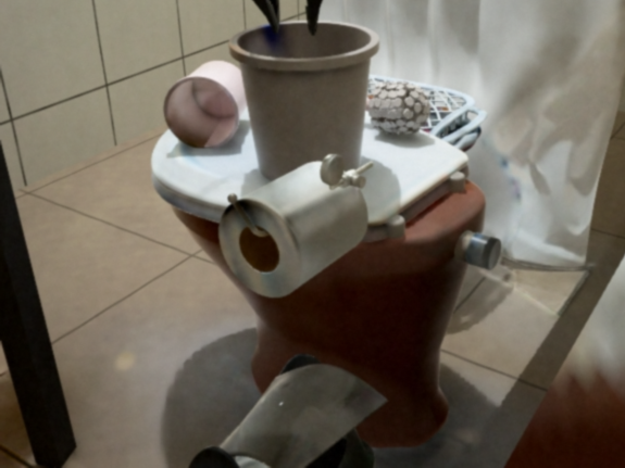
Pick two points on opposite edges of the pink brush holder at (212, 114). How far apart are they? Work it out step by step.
Real size ≈ 11.7 cm
Edge pixels: (198, 68), (212, 148)
Size in pixels = sqrt((212 - 198)^2 + (148 - 68)^2) = 81 px
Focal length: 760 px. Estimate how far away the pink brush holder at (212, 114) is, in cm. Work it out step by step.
Depth = focal length * real size / size in pixels = 760 * 11.7 / 81 = 109.8 cm
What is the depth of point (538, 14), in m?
1.47
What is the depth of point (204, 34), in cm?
236.2
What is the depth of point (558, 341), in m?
1.34
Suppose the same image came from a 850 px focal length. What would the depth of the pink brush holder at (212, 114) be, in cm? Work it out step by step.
Depth = focal length * real size / size in pixels = 850 * 11.7 / 81 = 122.8 cm
